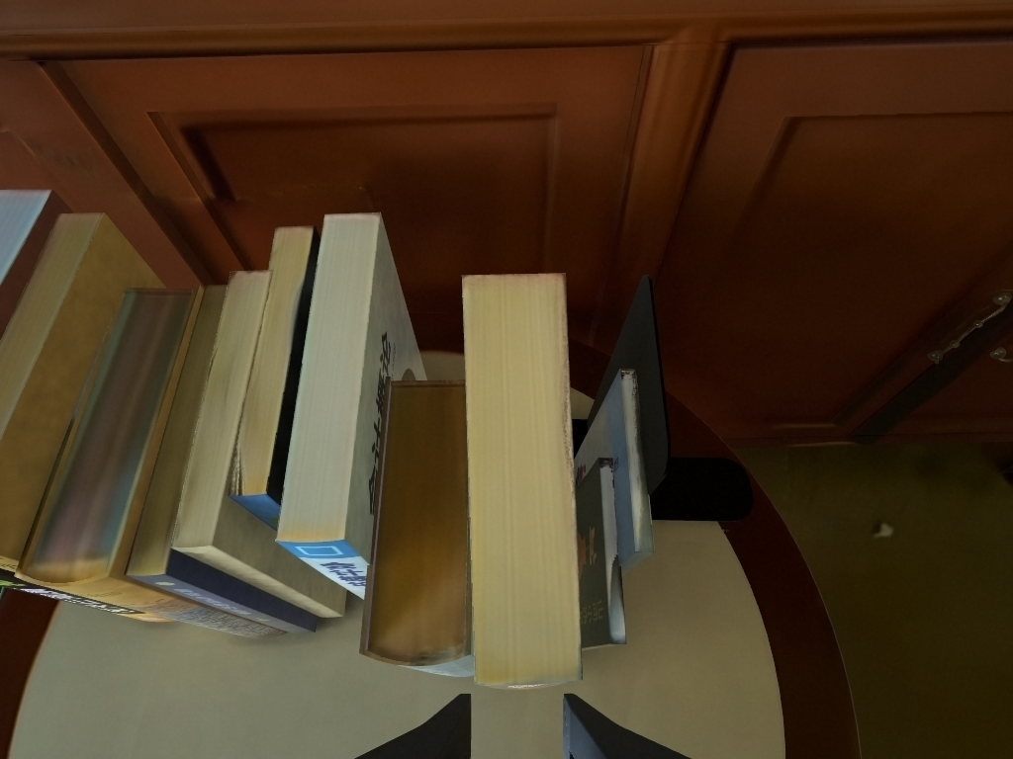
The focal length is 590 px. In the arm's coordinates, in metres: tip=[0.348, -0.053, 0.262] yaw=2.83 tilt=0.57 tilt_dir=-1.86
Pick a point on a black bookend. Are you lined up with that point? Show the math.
Black bookend: at (723, 485)
Spot straight below the gripper: (516, 712)
Offset right in the image ≈ 0.165 m
Offset up in the image ≈ 0.156 m
Image right, in the arm's axes = (cos(yaw), sin(yaw)) = (cos(2.83), sin(2.83)) = (-0.952, 0.307)
Image up, in the arm's axes = (-sin(yaw), cos(yaw)) = (-0.307, -0.952)
Move = offset right × image right + offset up × image up = 0.165 × (-0.952, 0.307) + 0.156 × (-0.307, -0.952) = (-0.205, -0.098) m
Goal = tip + move = (0.348, -0.053) + (-0.205, -0.098) = (0.143, -0.151) m
Length of the move = √((-0.205)² + (-0.098)²) = 0.227 m
Lined up (within 0.02 m)? 0.227 ≥ 0.02, so no
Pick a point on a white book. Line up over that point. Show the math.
White book: at (362, 294)
Spot straight below the gripper: (516, 712)
Offset right in the image ≈ -0.071 m
Offset up in the image ≈ 0.172 m
Image right, in the arm's axes = (cos(yaw), sin(yaw)) = (cos(2.83), sin(2.83)) = (-0.952, 0.307)
Image up, in the arm's axes = (-sin(yaw), cos(yaw)) = (-0.307, -0.952)
Move = offset right × image right + offset up × image up = -0.071 × (-0.952, 0.307) + 0.172 × (-0.307, -0.952) = (0.015, -0.186) m
Goal = tip + move = (0.348, -0.053) + (0.015, -0.186) = (0.363, -0.239) m
Length of the move = √(0.015² + (-0.186)²) = 0.187 m
Lined up already (within 0.02 m)? 0.187 ≥ 0.02, so no
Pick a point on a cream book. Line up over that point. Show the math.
Cream book: at (246, 548)
Spot straight below the gripper: (516, 712)
Offset right in the image ≈ -0.123 m
Offset up in the image ≈ 0.066 m
Image right, in the arm's axes = (cos(yaw), sin(yaw)) = (cos(2.83), sin(2.83)) = (-0.952, 0.307)
Image up, in the arm's axes = (-sin(yaw), cos(yaw)) = (-0.307, -0.952)
Move = offset right × image right + offset up × image up = -0.123 × (-0.952, 0.307) + 0.066 × (-0.307, -0.952) = (0.097, -0.101) m
Goal = tip + move = (0.348, -0.053) + (0.097, -0.101) = (0.445, -0.154) m
Length of the move = √(0.097² + (-0.101)²) = 0.140 m
Lined up already (within 0.02 m)? 0.140 ≥ 0.02, so no
